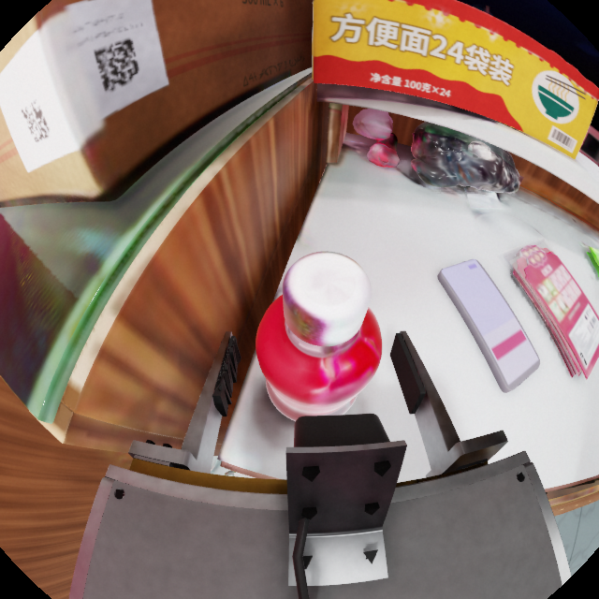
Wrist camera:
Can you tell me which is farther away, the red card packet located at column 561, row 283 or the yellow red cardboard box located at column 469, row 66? The red card packet, by depth.
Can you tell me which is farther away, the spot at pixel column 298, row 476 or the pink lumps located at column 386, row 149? The pink lumps located at column 386, row 149, by depth.
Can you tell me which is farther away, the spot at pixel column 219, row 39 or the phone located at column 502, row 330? The phone located at column 502, row 330, by depth.
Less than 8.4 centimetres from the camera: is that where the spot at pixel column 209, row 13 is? No.
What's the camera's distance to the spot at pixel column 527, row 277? Close to 260 millimetres.
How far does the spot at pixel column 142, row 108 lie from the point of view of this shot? Around 108 millimetres.
